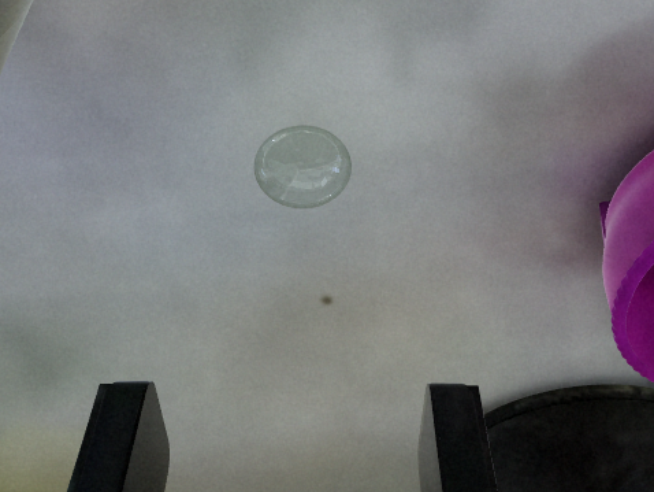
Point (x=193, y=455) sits 9.3 inches from the camera.
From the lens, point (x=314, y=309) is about 7.4 inches away.
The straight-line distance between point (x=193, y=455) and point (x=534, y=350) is 4.7 inches.
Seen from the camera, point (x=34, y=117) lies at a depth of 5.9 inches.
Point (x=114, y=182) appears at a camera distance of 6.4 inches.
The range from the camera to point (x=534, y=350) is 7.7 inches.
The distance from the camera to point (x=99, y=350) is 7.9 inches.
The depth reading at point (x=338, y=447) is 9.0 inches.
